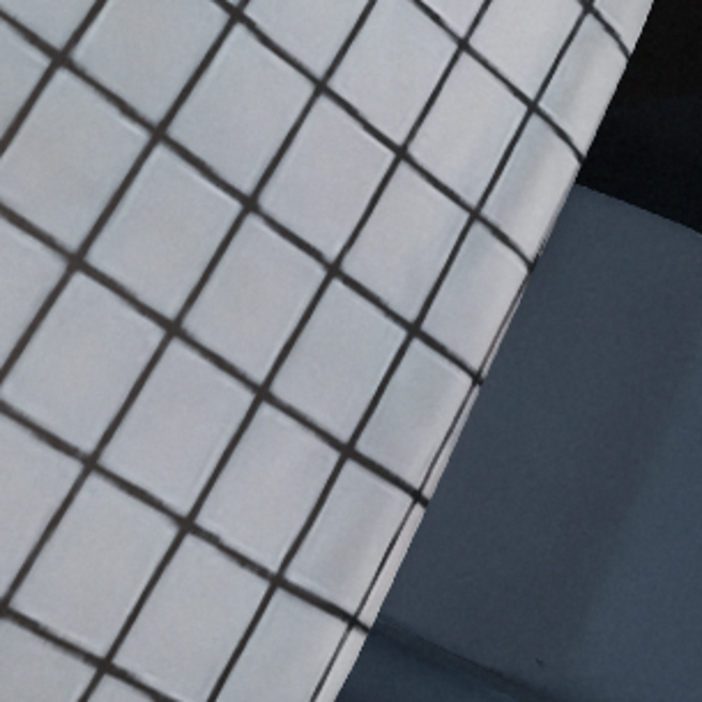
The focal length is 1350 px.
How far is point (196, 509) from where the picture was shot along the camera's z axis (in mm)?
424

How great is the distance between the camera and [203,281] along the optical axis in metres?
0.42

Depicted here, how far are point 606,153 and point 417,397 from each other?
1.315 ft

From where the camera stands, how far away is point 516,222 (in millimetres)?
481

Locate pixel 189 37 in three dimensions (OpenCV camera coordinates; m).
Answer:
(-0.050, -0.098, 0.413)

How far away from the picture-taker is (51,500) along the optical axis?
1.313 ft

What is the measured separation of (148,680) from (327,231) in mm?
150

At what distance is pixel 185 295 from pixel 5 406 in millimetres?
64

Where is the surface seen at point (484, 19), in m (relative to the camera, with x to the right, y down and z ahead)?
(0.047, -0.117, 0.469)

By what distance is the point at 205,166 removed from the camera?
419 mm

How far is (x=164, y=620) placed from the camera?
0.42 meters

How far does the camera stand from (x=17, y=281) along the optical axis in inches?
15.38

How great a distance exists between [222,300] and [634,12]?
203 millimetres

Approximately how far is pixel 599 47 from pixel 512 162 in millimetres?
61

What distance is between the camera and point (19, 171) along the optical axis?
15.31 inches

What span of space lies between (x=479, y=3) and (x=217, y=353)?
0.16 meters

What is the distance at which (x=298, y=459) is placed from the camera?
1.446ft

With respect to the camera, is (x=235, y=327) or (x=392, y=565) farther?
(x=392, y=565)

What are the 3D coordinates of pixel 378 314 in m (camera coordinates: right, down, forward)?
(0.009, -0.013, 0.453)
